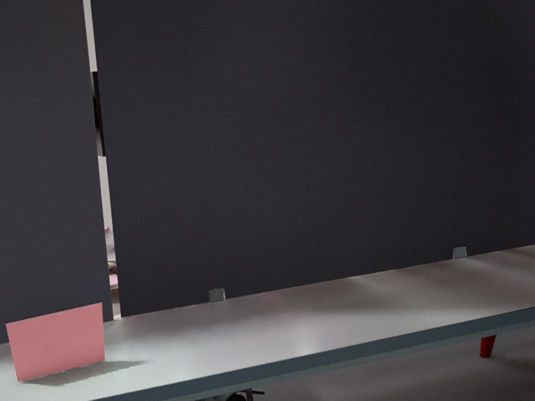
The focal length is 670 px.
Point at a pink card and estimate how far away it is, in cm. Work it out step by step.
Pixel: (58, 338)
Edges: (11, 352), (103, 332)
Size in pixels = sqrt((103 - 11)^2 + (352 - 332)^2) = 94 px
Actual size: about 11.4 cm
Distance = focal length * actual size / size in pixels = 670 * 11.4 / 94 = 81.3 cm
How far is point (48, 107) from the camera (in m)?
1.010
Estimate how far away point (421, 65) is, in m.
1.061
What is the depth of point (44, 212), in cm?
100.6
